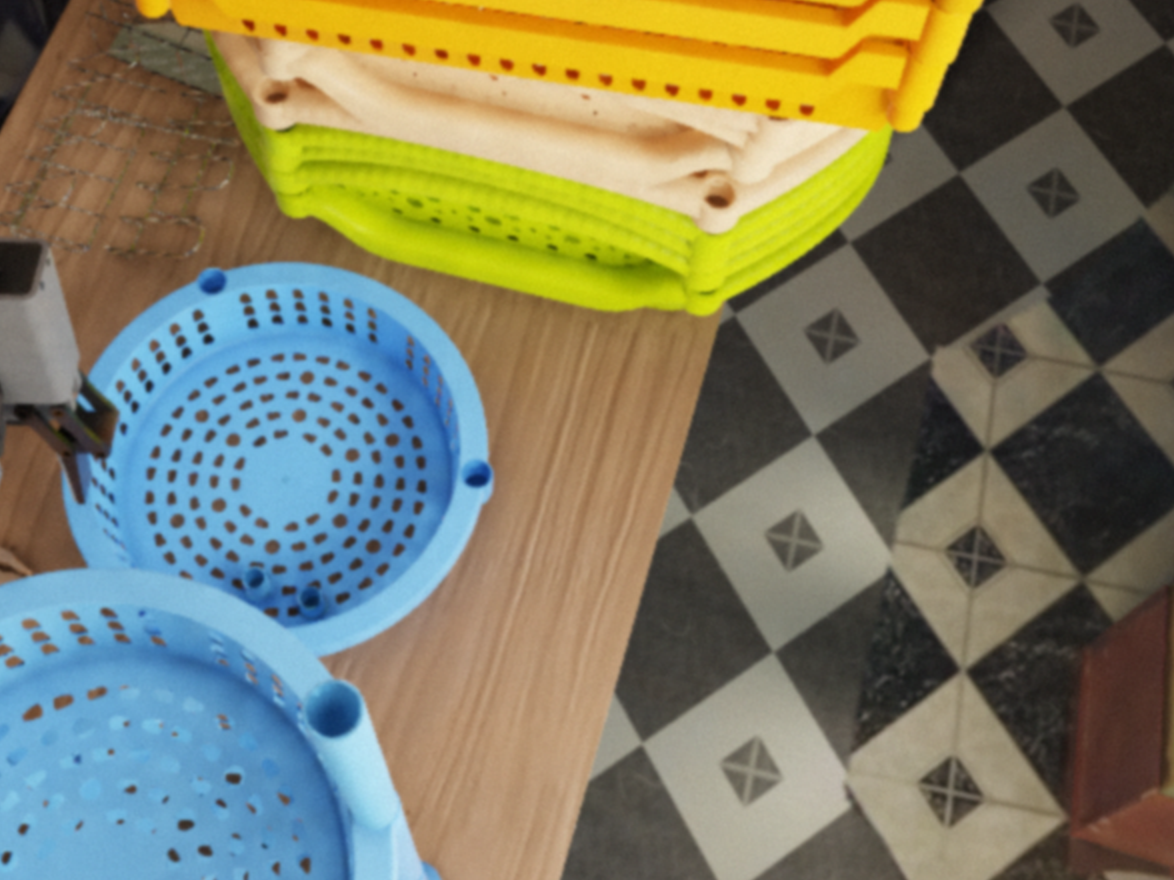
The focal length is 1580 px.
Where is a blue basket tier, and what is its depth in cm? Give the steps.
Location: (293, 477)
Edges: (92, 368), (475, 519)
Apparent size = √((475 - 92)² + (519 - 368)²) = 412 px
Actual size ≈ 29.3 cm
Depth = focal length × actual size / apparent size = 1580 × 29.3 / 412 = 112.4 cm
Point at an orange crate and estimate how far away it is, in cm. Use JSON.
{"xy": [911, 89], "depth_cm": 82.0}
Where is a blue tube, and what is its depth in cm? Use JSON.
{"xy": [323, 713], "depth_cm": 57.6}
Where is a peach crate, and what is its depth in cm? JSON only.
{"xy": [769, 159], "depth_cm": 94.3}
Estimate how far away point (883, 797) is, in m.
1.754
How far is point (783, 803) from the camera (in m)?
1.751
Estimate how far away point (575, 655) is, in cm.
109.0
